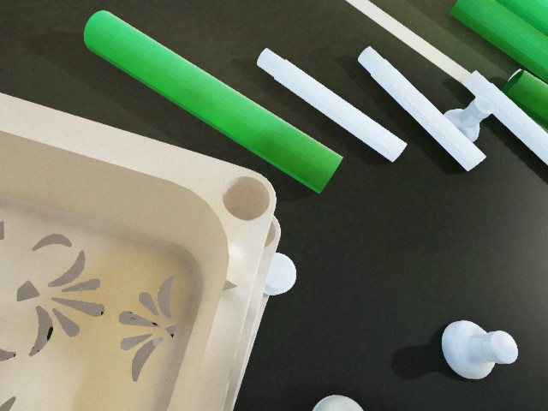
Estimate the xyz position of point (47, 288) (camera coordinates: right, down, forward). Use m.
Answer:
(-0.083, 0.031, 0.130)

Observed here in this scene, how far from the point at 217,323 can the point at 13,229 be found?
9.4 centimetres

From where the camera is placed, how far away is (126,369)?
0.12m

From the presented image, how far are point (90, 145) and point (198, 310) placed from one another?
7.0 centimetres

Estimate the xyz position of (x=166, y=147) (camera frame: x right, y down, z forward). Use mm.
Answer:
(-34, -18, 110)

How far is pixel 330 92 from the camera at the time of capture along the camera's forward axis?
278 mm

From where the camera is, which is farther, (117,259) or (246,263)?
(117,259)

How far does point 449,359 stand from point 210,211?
0.20 meters

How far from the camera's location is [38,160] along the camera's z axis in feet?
0.36

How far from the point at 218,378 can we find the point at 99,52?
24.5 centimetres

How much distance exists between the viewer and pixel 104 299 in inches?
5.20

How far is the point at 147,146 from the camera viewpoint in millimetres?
109

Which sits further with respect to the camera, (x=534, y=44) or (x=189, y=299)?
(x=534, y=44)

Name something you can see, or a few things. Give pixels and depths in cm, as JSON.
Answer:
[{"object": "white rod", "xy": [489, 91], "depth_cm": 32.2}]

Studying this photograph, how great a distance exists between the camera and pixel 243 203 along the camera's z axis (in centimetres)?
13.0

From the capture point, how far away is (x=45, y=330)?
0.508ft

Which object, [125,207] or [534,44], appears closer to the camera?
[125,207]

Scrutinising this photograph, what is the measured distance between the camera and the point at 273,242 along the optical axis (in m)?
0.14
